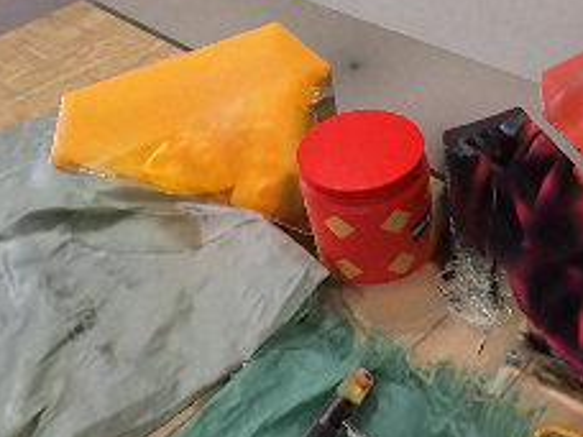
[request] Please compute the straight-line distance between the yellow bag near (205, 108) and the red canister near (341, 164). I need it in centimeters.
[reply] around 27.6 cm
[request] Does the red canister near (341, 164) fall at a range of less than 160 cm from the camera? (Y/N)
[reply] Y
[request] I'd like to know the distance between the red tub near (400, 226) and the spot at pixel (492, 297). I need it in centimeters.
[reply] around 15.5 cm
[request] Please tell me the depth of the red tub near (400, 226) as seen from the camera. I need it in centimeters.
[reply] around 77.5 cm
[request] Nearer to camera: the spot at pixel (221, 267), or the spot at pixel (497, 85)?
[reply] the spot at pixel (221, 267)
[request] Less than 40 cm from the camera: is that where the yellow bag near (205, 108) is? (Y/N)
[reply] N
